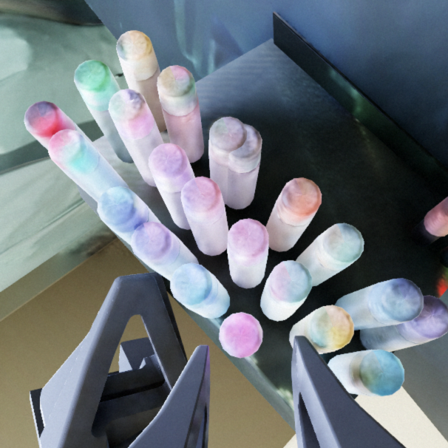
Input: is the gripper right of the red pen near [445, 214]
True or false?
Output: False
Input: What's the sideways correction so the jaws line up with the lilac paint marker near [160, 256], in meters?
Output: Left by 0.025 m
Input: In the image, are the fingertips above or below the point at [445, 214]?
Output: Below
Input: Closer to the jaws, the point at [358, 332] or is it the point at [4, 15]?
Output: The point at [358, 332]
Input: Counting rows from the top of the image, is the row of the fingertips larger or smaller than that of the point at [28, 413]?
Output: Smaller
